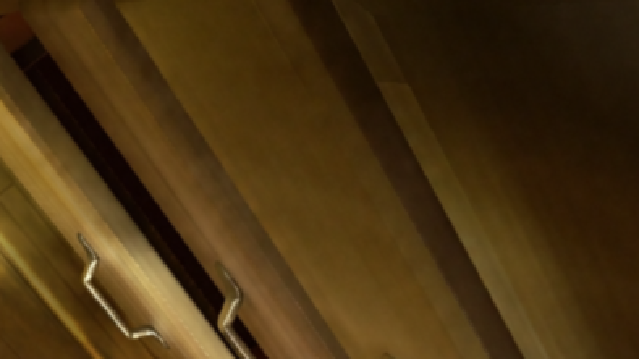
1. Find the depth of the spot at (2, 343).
about 33.9 inches
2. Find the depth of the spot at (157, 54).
about 12.3 inches
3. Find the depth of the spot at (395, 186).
about 9.6 inches
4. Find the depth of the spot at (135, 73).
about 14.4 inches
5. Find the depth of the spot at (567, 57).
about 5.8 inches
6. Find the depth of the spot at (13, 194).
about 33.4 inches
